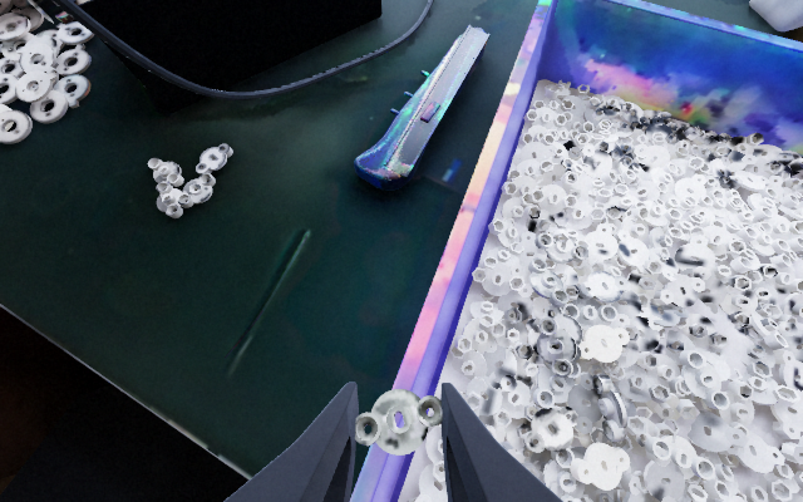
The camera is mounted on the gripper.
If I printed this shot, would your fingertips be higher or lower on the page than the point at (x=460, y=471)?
In the shot, the fingertips appear higher than the point at (x=460, y=471).
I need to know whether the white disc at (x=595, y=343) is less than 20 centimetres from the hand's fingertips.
yes
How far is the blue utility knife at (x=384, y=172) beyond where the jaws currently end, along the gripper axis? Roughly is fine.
14 centimetres from the fingertips.
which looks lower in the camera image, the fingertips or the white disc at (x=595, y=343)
In the camera image, the fingertips appear lower than the white disc at (x=595, y=343).
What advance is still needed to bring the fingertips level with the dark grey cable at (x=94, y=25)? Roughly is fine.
I'd say 7 centimetres.
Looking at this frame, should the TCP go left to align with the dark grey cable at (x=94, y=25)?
yes
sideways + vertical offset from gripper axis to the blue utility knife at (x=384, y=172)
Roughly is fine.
Shift 1 centimetre to the left and 5 centimetres up.
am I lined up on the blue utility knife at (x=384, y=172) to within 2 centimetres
no
